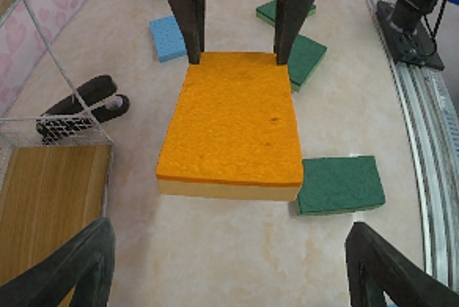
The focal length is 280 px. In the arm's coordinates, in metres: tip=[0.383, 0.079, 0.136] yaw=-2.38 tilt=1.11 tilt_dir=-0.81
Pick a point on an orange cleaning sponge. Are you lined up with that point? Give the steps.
Orange cleaning sponge: pixel (222, 139)
Going straight down, the gripper lands at: (234, 272)
Offset right in the image ≈ -0.005 m
Offset up in the image ≈ 0.050 m
Image right, in the arm's axes = (cos(yaw), sin(yaw)) = (cos(-2.38), sin(-2.38)) = (-0.724, -0.690)
Image up, in the arm's axes = (-sin(yaw), cos(yaw)) = (0.690, -0.724)
Move = offset right × image right + offset up × image up = -0.005 × (-0.724, -0.690) + 0.050 × (0.690, -0.724) = (0.038, -0.033) m
Target = tip + move = (0.383, 0.079) + (0.038, -0.033) = (0.421, 0.046) m
Distance to move = √(0.038² + (-0.033)²) = 0.050 m
Lined up (within 0.02 m)? 0.050 ≥ 0.02, so no
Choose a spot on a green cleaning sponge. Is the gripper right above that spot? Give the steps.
Green cleaning sponge: pixel (354, 184)
Going straight down, the gripper lands at: (234, 272)
Offset right in the image ≈ 0.147 m
Offset up in the image ≈ 0.098 m
Image right, in the arm's axes = (cos(yaw), sin(yaw)) = (cos(-2.38), sin(-2.38)) = (-0.724, -0.690)
Image up, in the arm's axes = (-sin(yaw), cos(yaw)) = (0.690, -0.724)
Move = offset right × image right + offset up × image up = 0.147 × (-0.724, -0.690) + 0.098 × (0.690, -0.724) = (-0.039, -0.172) m
Target = tip + move = (0.383, 0.079) + (-0.039, -0.172) = (0.344, -0.093) m
Distance to move = √((-0.039)² + (-0.172)²) = 0.176 m
Lined up (within 0.02 m)? 0.176 ≥ 0.02, so no
